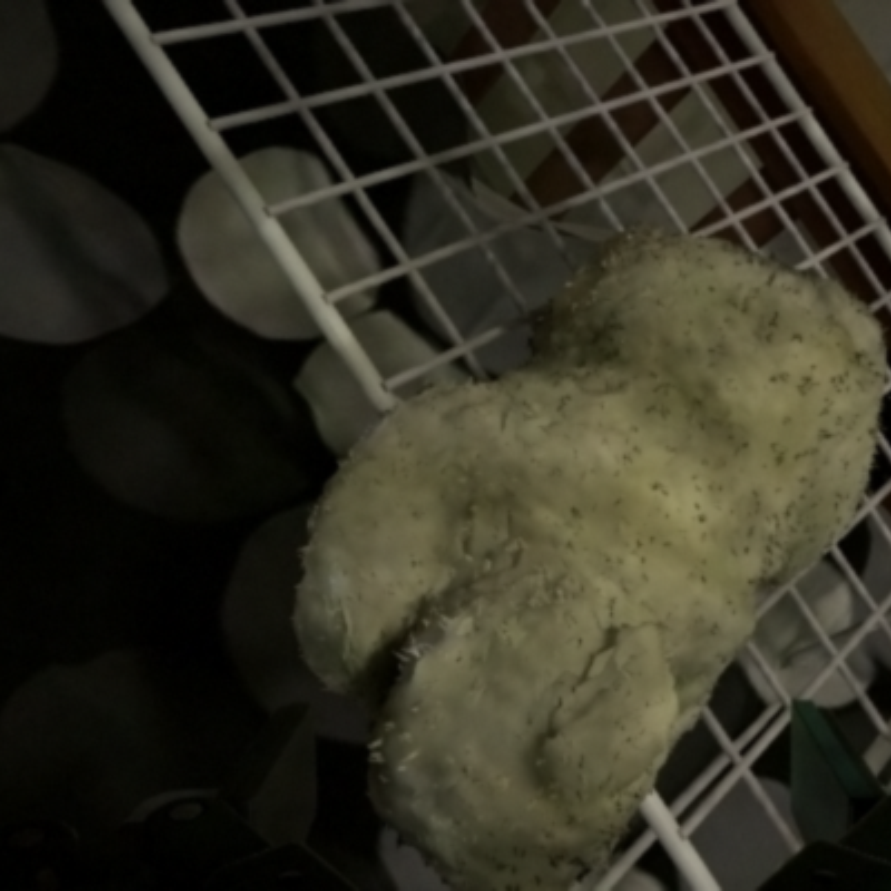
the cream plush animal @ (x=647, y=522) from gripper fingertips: 4.3 centimetres
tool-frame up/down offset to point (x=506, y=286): up by 8.4 centimetres
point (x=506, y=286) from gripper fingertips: 14.2 centimetres
